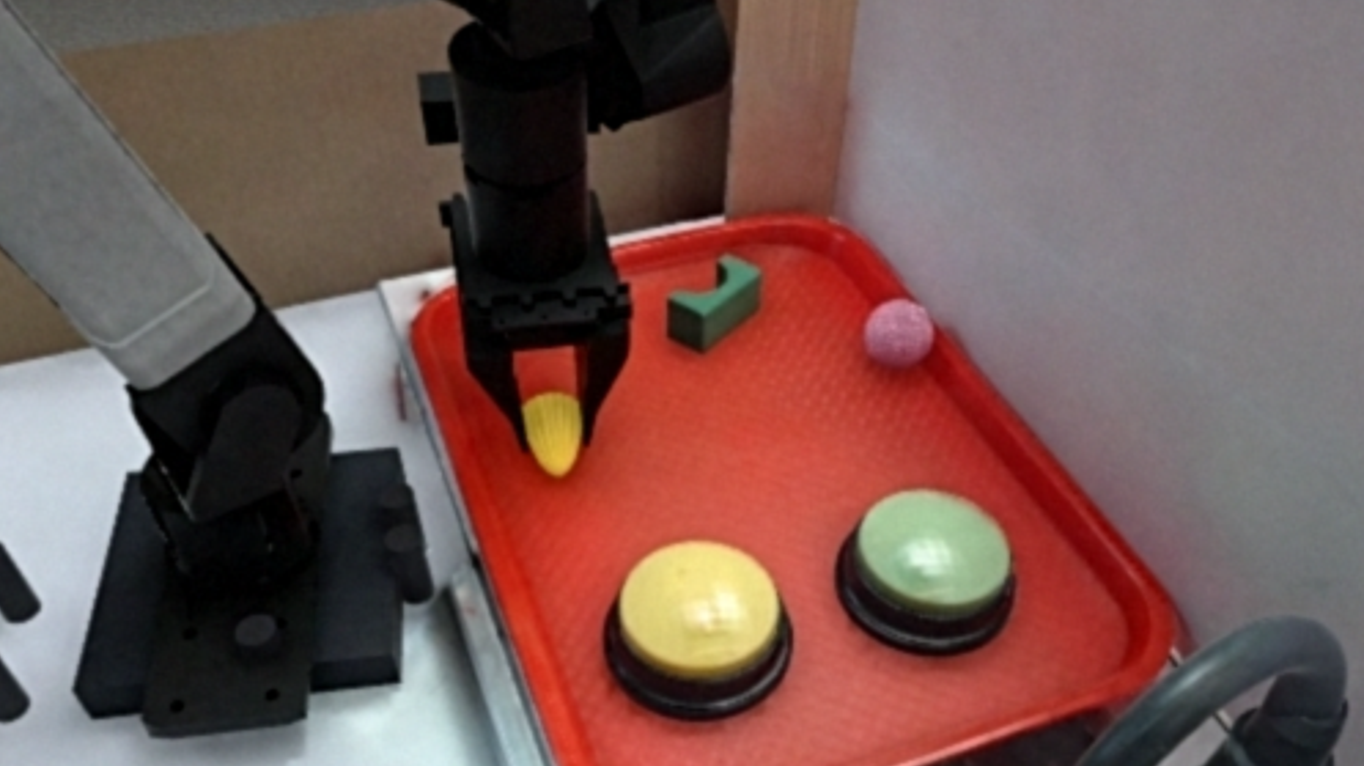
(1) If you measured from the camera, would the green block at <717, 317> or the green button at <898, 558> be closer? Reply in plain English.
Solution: Between the green block at <717, 317> and the green button at <898, 558>, the one more in the foreground is the green button.
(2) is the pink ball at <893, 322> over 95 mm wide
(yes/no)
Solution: no
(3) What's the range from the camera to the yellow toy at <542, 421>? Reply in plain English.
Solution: The distance between the lens and the yellow toy at <542, 421> is 600 mm.
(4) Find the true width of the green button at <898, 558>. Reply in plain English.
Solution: The physical width of the green button at <898, 558> comes out to 86 mm.
